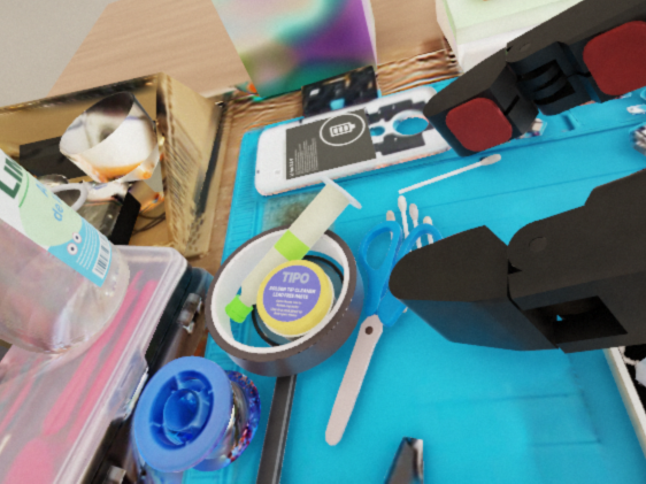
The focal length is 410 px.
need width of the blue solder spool roughly 0.063m
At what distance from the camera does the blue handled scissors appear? roughly 0.230m
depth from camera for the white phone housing roughly 0.329m
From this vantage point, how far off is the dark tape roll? roughly 0.273m
